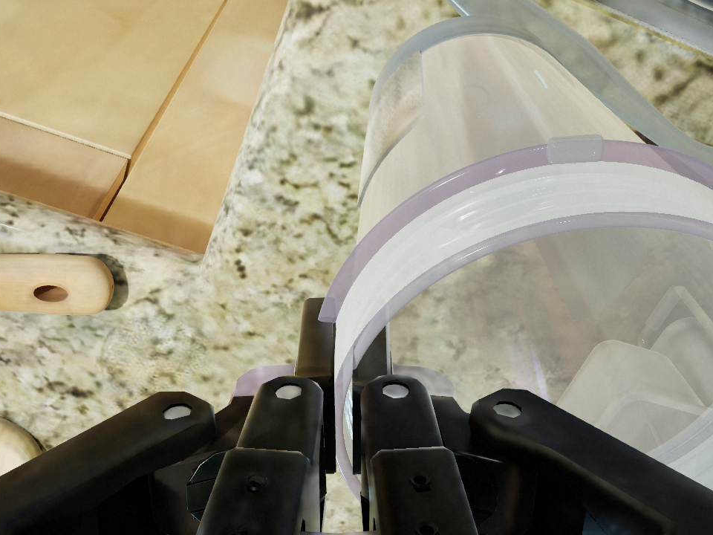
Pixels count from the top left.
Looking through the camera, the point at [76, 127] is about 52.8 cm away.
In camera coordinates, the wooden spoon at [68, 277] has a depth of 36.2 cm.
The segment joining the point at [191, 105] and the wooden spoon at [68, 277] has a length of 30.7 cm.
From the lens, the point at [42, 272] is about 36.1 cm away.
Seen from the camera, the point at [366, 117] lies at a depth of 33.7 cm.
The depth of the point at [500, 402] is 12.8 cm.
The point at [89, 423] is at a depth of 44.0 cm.
